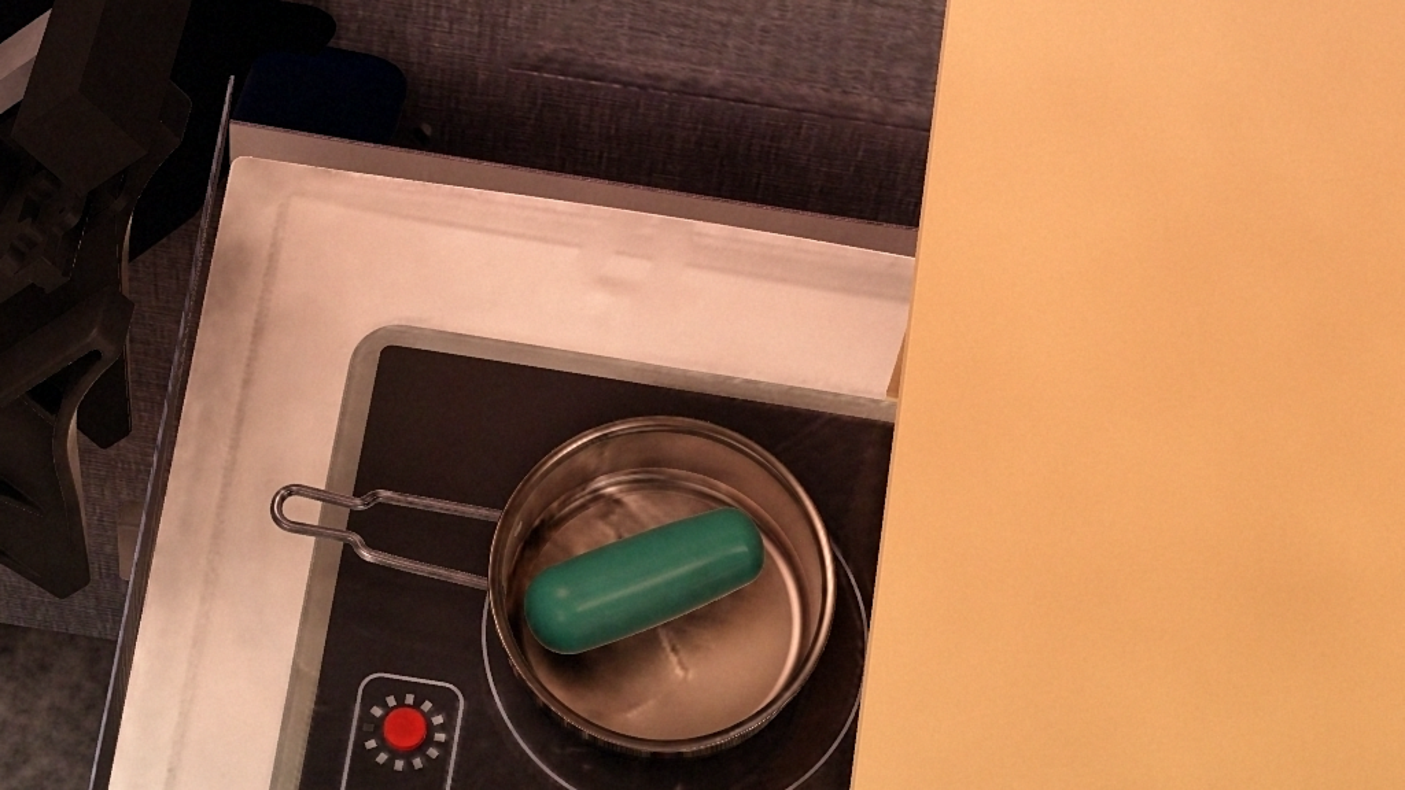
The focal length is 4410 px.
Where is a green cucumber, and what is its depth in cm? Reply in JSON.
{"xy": [586, 595], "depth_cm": 120.6}
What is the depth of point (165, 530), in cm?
123.8
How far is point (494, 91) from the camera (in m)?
1.404
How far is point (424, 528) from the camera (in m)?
1.241
